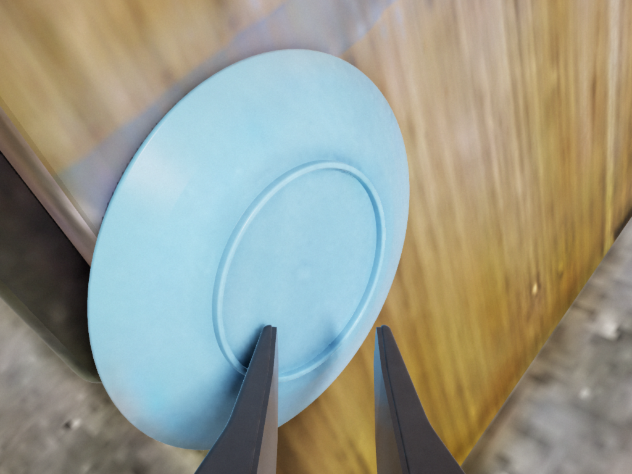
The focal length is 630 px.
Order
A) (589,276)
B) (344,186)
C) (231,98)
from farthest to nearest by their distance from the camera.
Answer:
(589,276) > (344,186) > (231,98)

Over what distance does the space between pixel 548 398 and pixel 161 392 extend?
21.9cm

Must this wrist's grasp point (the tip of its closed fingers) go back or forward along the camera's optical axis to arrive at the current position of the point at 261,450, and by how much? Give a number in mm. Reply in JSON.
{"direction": "back", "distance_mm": 29}

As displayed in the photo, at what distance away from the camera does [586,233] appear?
1.022ft

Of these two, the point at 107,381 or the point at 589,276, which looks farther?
the point at 589,276

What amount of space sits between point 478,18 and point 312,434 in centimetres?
13.3

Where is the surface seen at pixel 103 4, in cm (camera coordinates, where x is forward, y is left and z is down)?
(10.5, 3.5, -3.9)

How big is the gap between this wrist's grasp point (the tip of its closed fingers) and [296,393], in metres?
0.03

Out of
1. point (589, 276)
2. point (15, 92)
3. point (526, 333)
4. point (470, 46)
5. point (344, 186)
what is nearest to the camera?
point (15, 92)

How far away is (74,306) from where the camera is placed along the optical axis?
5.79 inches

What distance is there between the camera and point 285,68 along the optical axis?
0.436 feet

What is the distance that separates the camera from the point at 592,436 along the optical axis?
10.94 inches

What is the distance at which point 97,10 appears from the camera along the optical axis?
0.343 ft

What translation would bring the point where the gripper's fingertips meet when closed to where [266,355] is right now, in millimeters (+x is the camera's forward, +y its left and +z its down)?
(-12, 12, 0)

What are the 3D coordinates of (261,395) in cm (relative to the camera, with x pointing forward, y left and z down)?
(12.2, 1.1, 3.1)

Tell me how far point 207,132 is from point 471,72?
0.10m

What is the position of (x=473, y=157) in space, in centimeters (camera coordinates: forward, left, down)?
(20.9, -5.2, -2.6)

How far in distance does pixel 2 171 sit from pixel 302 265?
0.215ft

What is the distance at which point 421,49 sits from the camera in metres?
0.17

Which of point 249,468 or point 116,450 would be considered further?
point 116,450

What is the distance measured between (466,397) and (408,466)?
166 millimetres

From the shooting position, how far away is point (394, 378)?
12.6 centimetres

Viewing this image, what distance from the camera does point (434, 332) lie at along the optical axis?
0.744 ft

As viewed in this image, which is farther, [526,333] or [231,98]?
[526,333]

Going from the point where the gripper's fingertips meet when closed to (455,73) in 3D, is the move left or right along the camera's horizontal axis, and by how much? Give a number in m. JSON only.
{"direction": "right", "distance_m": 0.039}

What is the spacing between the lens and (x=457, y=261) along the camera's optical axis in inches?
8.78

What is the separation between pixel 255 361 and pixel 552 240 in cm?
19.4
